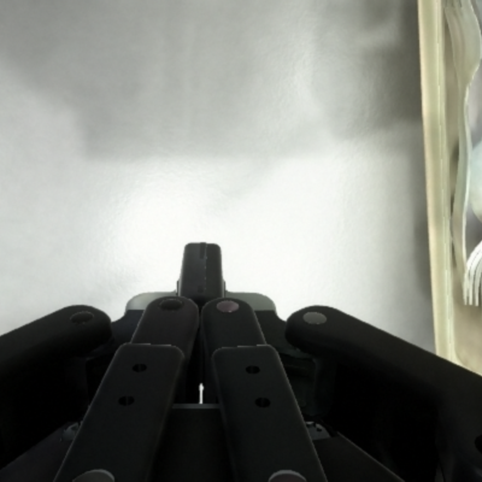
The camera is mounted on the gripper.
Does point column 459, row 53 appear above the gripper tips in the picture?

Yes

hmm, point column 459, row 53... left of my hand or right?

Right

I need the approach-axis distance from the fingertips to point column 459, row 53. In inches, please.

3.6 inches

